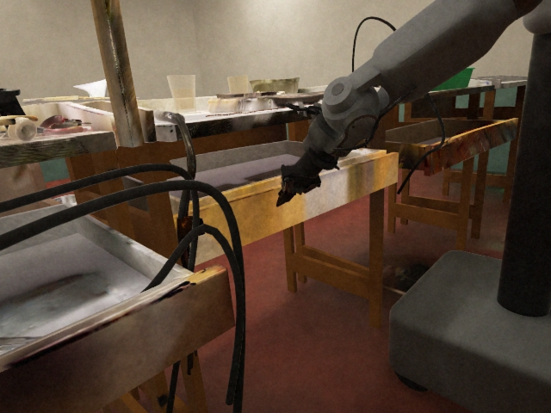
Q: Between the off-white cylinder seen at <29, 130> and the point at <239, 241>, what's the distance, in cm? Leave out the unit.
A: 28.7
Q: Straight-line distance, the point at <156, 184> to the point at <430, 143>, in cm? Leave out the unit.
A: 158.7
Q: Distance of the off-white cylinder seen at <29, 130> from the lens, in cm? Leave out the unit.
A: 41.6
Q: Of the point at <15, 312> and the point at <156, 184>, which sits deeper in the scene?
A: point at <15, 312>
